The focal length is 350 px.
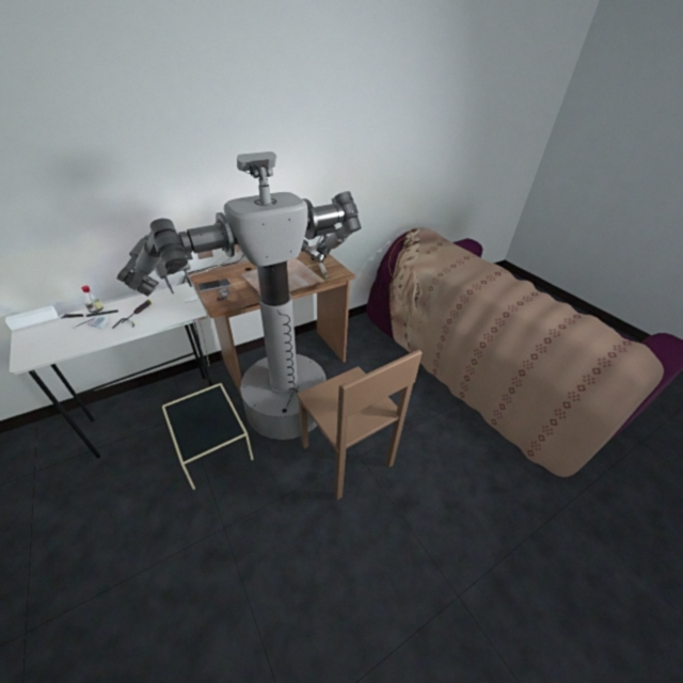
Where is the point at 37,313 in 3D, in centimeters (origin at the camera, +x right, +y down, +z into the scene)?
(-148.5, -13.8, 172.7)

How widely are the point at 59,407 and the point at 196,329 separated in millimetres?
875

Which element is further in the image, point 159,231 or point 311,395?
point 311,395

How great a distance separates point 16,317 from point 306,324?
1754 millimetres

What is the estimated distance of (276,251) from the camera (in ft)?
4.847

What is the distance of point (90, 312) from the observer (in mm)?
1818

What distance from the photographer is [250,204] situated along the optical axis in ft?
4.598

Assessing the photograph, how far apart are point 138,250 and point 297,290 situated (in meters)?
0.805

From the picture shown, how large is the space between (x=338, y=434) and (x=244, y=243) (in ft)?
2.883

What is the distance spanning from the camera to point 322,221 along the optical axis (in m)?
1.572

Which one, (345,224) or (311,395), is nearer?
(345,224)

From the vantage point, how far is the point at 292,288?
6.649ft

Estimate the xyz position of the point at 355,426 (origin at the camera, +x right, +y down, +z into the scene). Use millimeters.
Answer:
(69, 406, 1688)

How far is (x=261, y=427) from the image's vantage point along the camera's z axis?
2.032 m

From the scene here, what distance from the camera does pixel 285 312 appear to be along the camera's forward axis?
1.715 m

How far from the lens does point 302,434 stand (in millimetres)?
2015

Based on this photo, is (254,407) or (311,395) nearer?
(311,395)

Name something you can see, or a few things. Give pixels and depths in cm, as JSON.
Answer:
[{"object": "white box", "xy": [27, 316], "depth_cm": 170.8}]
